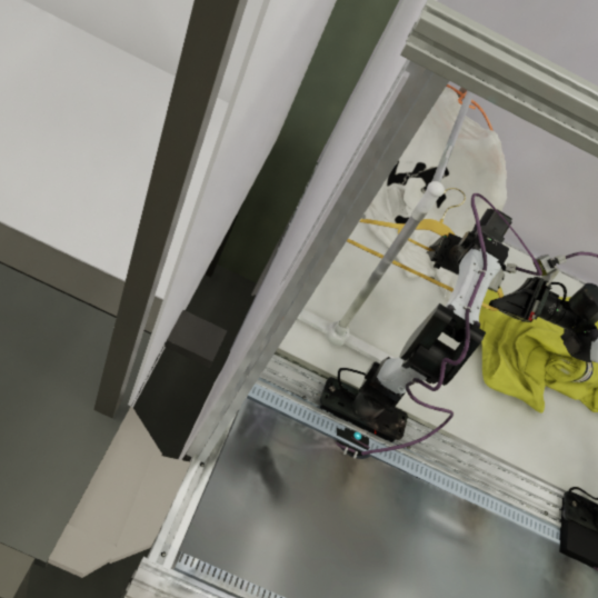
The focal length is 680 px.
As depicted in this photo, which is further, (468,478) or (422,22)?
(468,478)

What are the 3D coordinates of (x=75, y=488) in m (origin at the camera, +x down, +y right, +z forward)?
(0.344, -0.407, 1.232)

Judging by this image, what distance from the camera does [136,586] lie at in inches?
46.48

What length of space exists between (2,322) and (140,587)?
582 millimetres

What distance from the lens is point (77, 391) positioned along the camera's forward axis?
1333 millimetres

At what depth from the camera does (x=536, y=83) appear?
23.16 inches

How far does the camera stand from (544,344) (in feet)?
5.824

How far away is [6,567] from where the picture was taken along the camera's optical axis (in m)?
1.126

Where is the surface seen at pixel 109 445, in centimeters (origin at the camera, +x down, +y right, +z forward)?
(27.9, -36.2, 129.7)

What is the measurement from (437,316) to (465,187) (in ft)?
2.395

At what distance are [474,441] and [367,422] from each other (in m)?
0.288

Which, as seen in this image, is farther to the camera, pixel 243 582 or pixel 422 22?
pixel 243 582

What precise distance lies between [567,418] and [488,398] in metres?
0.226

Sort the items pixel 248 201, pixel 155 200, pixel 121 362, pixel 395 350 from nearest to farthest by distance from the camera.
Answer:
1. pixel 155 200
2. pixel 121 362
3. pixel 395 350
4. pixel 248 201

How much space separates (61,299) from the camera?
143.3 centimetres

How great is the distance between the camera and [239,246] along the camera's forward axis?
248.8 cm

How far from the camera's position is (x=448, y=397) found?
1.647 m
